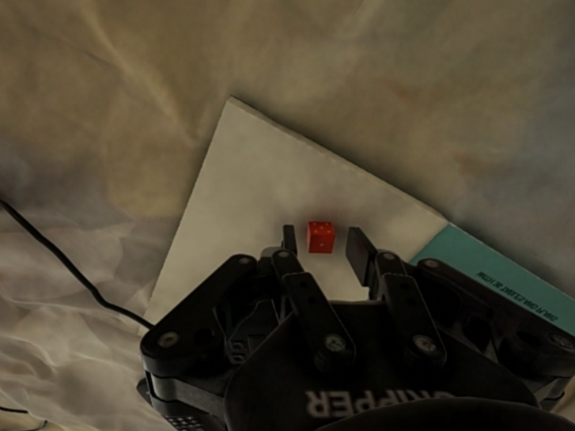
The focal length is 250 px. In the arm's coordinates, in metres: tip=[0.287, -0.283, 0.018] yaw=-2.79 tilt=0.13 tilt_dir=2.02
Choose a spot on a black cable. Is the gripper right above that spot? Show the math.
Black cable: pixel (8, 208)
Spot straight below the gripper: (318, 231)
Offset right in the picture ≈ -0.204 m
Offset up in the picture ≈ 0.010 m
Picture right, in the arm's axes = (cos(yaw), sin(yaw)) = (cos(-2.79), sin(-2.79)) = (-0.939, -0.344)
Picture up, in the arm's axes = (-sin(yaw), cos(yaw)) = (0.344, -0.939)
Move = offset right * picture right + offset up * picture up = -0.204 * (-0.939, -0.344) + 0.010 * (0.344, -0.939) = (0.195, 0.061) m
Goal = tip + move = (0.287, -0.283) + (0.195, 0.061) = (0.482, -0.222) m
Distance to move = sqrt(0.195^2 + 0.061^2) = 0.204 m
Lined up (within 0.02 m)? 0.204 >= 0.02, so no
